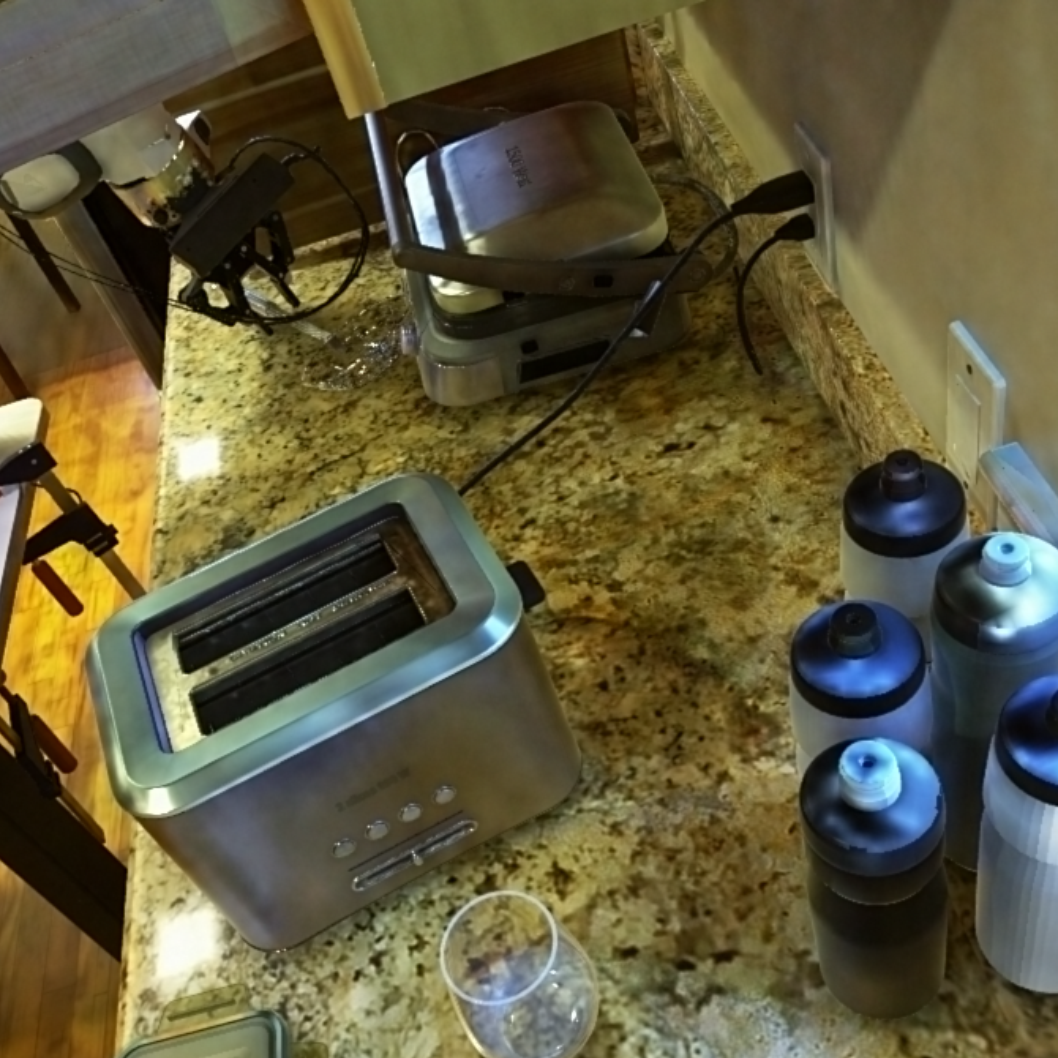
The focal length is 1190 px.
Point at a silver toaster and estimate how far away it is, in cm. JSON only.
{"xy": [251, 736], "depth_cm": 67.2}
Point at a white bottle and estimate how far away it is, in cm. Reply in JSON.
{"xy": [1047, 907], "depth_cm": 59.3}
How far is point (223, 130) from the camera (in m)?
1.28
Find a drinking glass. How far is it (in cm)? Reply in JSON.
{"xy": [520, 979], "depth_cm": 74.2}
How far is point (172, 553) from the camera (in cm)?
111.1
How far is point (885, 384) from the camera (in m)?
0.89
